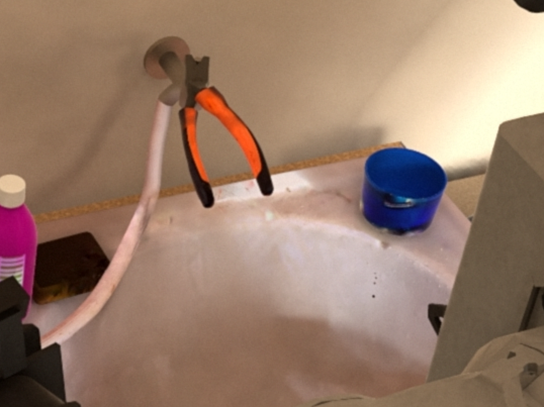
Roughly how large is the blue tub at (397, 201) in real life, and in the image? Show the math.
True size ≈ 10.8 cm
Edge pixels: (386, 233), (413, 150)
Apparent size = √((413 − 386)² + (233 − 150)²) = 87 px
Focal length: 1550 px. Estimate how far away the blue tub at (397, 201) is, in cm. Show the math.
Depth = focal length × true size ÷ apparent size = 1550 × 10.8 ÷ 87 = 192.4 cm
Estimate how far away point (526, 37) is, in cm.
192.0
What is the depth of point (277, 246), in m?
1.819
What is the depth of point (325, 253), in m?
1.819
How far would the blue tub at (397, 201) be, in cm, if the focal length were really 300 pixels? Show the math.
Depth = focal length × true size ÷ apparent size = 300 × 10.8 ÷ 87 = 37.2 cm
